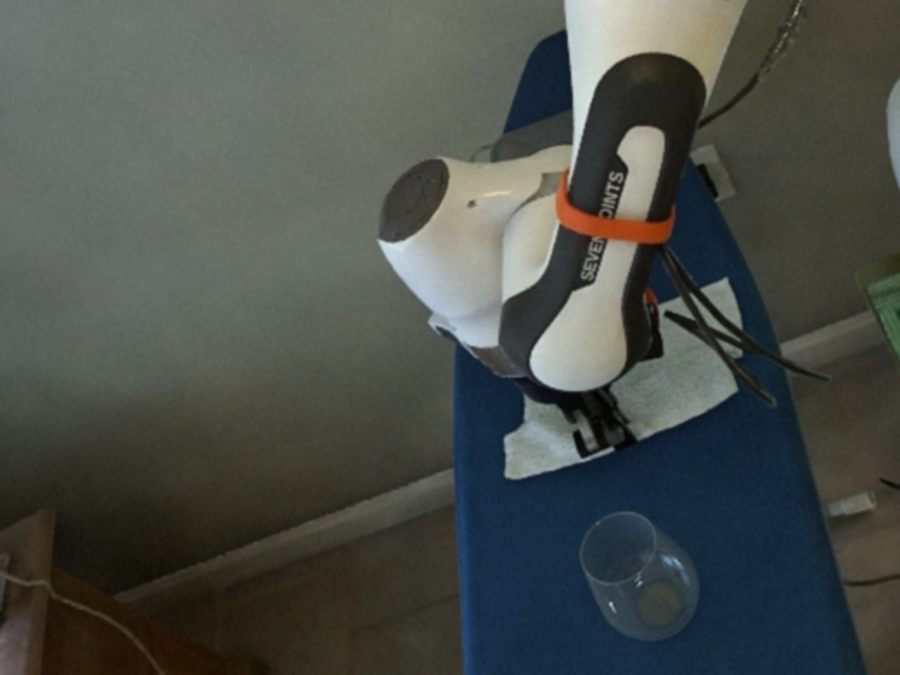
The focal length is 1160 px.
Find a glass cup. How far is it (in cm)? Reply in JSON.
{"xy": [644, 573], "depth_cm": 93.2}
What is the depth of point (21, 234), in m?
1.681
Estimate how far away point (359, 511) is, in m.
2.340
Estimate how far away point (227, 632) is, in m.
2.418
